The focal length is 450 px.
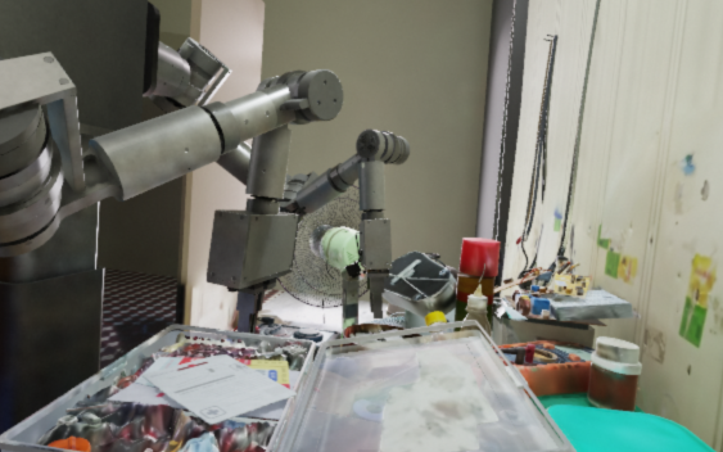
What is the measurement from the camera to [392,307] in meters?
1.651

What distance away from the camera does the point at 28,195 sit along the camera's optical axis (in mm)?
279

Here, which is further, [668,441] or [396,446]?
[668,441]

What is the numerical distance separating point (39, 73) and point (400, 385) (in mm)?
344

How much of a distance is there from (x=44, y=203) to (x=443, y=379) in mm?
331

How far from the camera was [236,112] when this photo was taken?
0.445 m

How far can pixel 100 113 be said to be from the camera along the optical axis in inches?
24.79

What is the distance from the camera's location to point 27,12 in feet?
1.627

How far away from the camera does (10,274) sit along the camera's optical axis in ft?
1.772

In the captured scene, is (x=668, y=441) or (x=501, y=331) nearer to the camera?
(x=668, y=441)

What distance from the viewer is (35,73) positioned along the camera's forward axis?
0.250 metres

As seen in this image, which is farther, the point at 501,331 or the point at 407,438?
the point at 501,331

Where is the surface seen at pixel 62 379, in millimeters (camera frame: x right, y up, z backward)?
(-426, -218, -613)

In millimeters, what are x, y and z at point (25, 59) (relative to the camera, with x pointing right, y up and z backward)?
(-204, 101, -251)

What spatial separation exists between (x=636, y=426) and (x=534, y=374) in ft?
0.373

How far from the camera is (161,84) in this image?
84.4cm

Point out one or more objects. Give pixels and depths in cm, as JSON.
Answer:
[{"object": "white card", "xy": [204, 397], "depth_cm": 34.7}, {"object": "clear plastic box", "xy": [444, 426], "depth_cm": 30.9}, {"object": "white capped brown bottle", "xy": [609, 384], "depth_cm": 55.2}]

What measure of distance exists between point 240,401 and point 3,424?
43.0 centimetres
